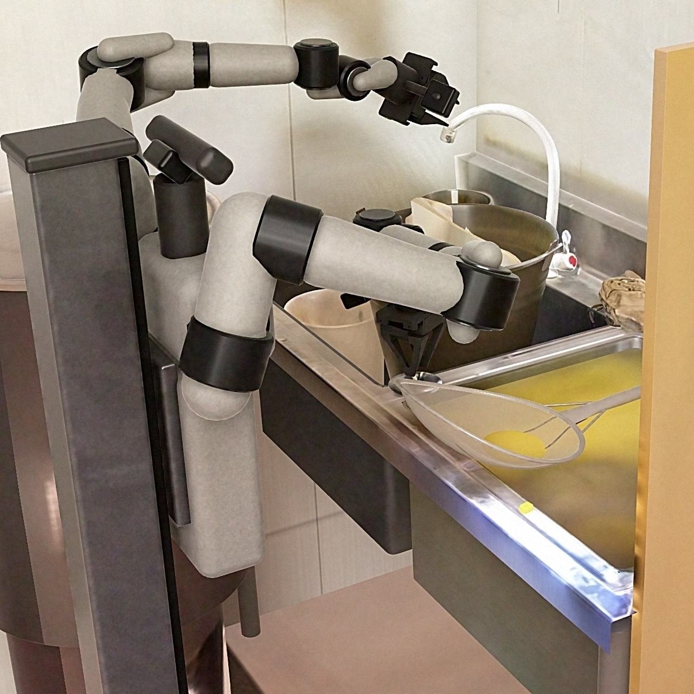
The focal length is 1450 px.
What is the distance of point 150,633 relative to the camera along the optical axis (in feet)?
6.025

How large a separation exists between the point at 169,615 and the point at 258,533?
15.9 centimetres

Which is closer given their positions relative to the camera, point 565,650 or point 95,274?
point 95,274

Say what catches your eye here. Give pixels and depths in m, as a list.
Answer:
- white tap spout (552,200): 2.362 m
- strainer (439,409): 1.970 m
- beige rag (614,293): 2.239 m

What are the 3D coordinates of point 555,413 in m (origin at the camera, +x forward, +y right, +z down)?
(1.965, 0.282, 0.090)

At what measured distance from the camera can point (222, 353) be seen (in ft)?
5.182

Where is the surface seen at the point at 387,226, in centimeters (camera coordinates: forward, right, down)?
(184.1, 5.1, -15.2)

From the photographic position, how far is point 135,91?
1.957 metres

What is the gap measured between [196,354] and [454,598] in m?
0.638

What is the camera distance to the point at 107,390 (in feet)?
5.528

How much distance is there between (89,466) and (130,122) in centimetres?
45.8

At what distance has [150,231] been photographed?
1.808 meters

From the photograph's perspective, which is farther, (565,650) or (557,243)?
(557,243)

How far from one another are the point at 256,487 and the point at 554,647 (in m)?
0.419

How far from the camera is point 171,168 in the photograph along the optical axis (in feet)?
5.401

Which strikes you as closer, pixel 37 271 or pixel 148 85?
pixel 37 271

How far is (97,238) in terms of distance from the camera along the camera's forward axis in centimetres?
161.2

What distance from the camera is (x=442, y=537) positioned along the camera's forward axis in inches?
79.26
